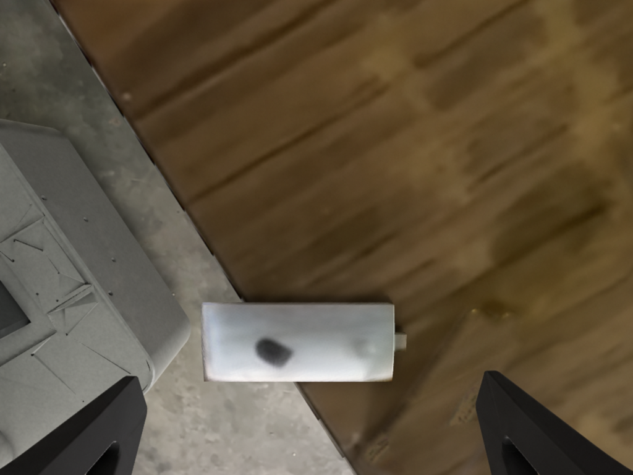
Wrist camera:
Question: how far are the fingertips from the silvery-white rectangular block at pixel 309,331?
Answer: 2.7 cm from the fingertips.

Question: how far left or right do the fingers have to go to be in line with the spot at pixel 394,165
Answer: Estimate: 2.7 cm to the right.

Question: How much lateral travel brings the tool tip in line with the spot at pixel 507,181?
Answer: Roughly 6.3 cm to the right for the spot at pixel 507,181.

